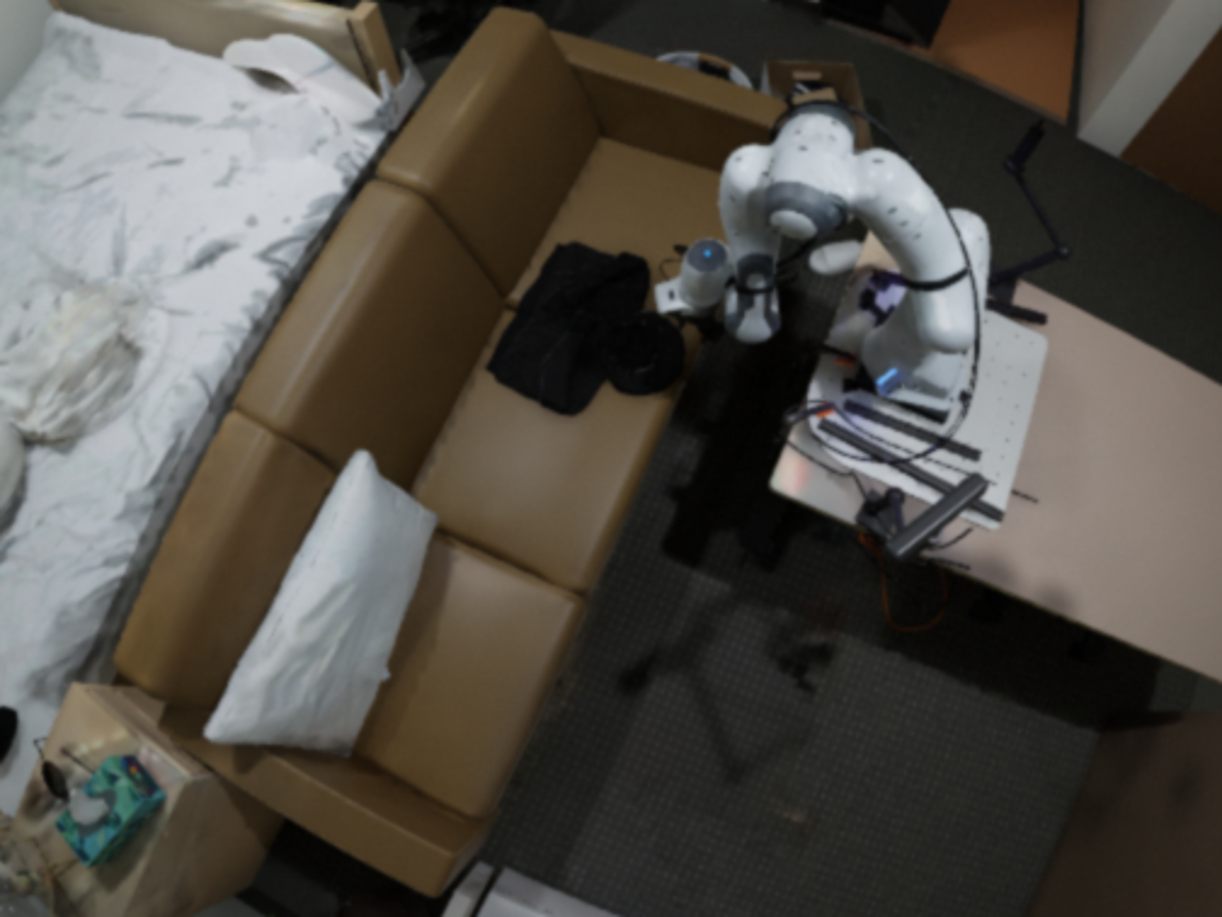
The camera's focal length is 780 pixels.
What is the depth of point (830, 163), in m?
1.01
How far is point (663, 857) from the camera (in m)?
1.84
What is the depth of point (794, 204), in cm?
100.2
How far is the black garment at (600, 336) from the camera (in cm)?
198.8
